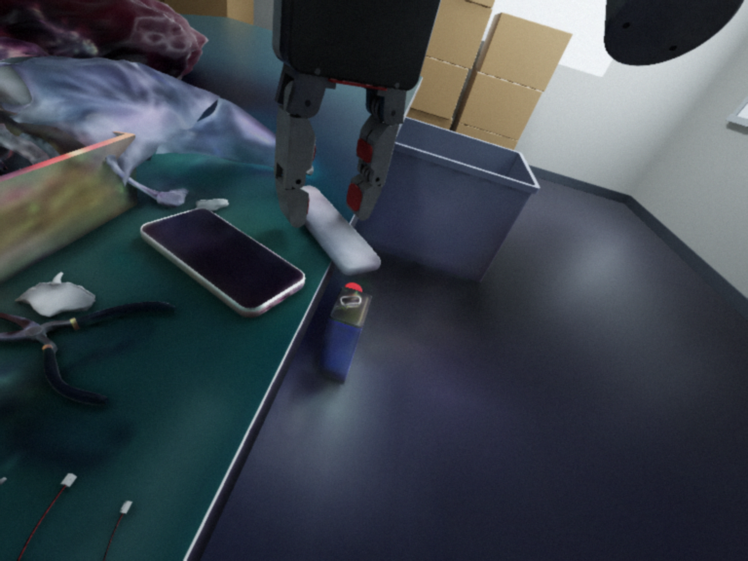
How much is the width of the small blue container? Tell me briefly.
About 10.8 centimetres.

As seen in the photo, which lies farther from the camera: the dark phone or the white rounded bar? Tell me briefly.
The white rounded bar.

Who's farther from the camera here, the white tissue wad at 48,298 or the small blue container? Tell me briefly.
That's the small blue container.

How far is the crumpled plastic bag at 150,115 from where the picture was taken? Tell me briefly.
It's roughly 37.5 centimetres from the lens.

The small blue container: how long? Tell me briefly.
It's 33.8 centimetres long.

